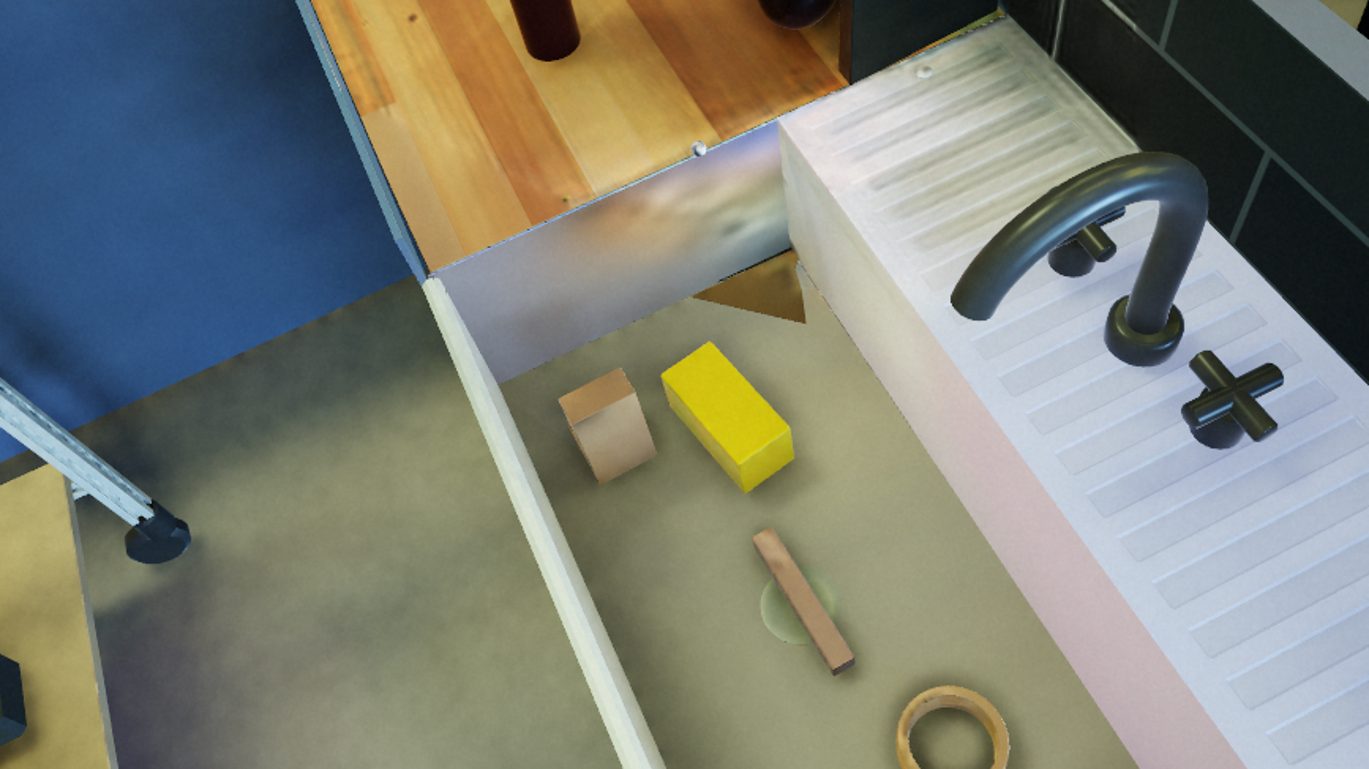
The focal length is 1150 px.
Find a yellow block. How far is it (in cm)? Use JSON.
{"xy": [766, 444], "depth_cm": 48.8}
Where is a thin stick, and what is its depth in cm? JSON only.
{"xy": [825, 641], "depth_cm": 45.9}
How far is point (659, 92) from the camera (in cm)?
51.9
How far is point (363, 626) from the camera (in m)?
0.990
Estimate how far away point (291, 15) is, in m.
0.887
